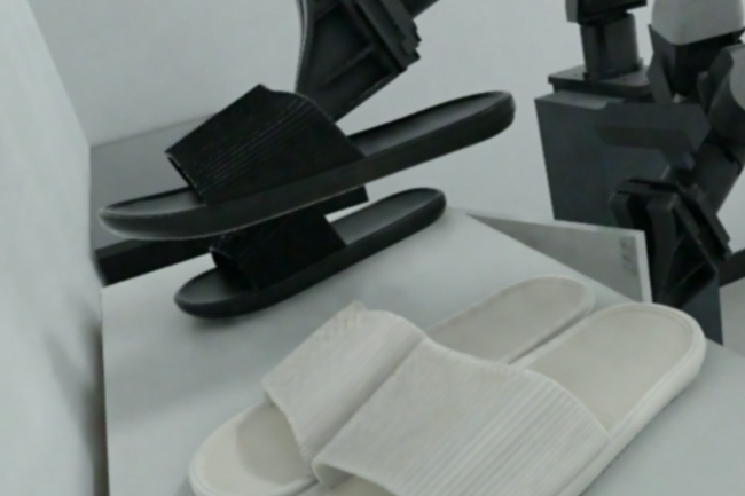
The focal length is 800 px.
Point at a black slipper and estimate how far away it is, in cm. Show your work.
Pixel: (260, 178)
Edge pixels: (282, 90), (320, 200)
Apparent span = √((320 − 282)² + (200 − 90)²) = 116 px
True span ≈ 6.5 cm
Distance = focal length × true span / apparent span = 800 × 6.5 / 116 = 44.8 cm
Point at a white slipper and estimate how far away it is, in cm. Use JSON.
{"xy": [572, 401], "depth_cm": 32.8}
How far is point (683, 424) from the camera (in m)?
0.37
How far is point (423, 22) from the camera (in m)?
1.83
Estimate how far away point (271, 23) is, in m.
1.70
